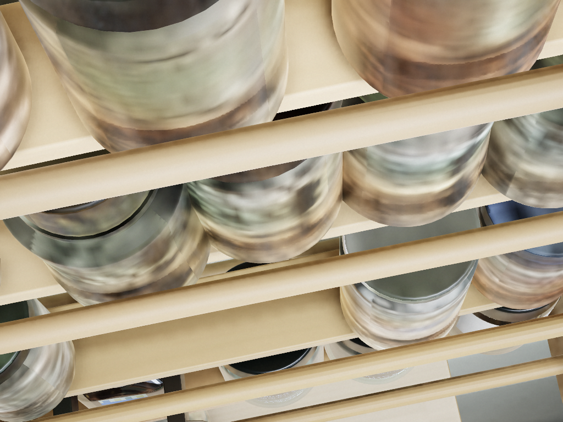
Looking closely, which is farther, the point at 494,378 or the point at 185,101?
the point at 494,378

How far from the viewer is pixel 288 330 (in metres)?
0.63

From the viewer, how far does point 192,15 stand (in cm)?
25.4

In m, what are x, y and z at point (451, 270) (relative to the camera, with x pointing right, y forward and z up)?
(0.052, 0.519, -0.018)

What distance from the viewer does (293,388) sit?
58.2 cm

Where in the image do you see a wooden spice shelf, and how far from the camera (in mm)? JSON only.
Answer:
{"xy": [340, 128], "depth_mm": 302}

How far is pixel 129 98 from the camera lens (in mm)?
289

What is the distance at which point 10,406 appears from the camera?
57.6 cm

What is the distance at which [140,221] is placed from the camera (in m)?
0.39

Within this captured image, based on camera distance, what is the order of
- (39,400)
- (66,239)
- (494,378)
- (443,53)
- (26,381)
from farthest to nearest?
(494,378) > (39,400) > (26,381) > (66,239) > (443,53)

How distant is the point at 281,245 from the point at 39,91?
115mm

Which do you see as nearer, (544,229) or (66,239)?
(66,239)

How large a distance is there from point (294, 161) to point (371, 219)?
0.311 feet

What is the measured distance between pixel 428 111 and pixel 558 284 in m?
0.29

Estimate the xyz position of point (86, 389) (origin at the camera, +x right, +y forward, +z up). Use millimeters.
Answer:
(-73, 626, -67)

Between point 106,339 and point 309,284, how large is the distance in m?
0.22

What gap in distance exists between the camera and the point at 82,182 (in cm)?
30.1

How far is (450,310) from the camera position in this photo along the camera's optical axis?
55.6 cm
